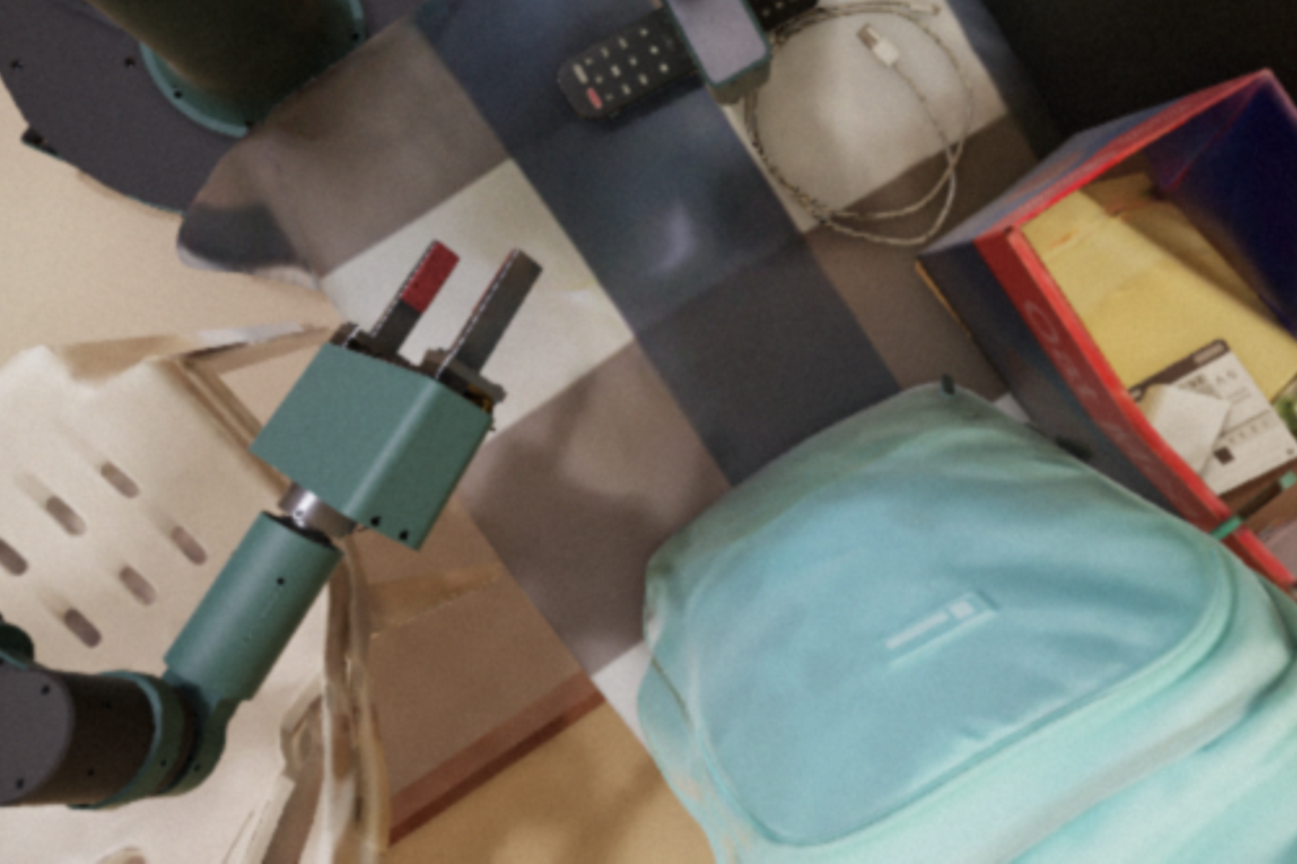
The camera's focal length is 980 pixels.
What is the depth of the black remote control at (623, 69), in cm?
72.5
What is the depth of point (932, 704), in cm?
40.9
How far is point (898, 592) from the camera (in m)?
0.487
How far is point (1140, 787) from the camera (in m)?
0.363
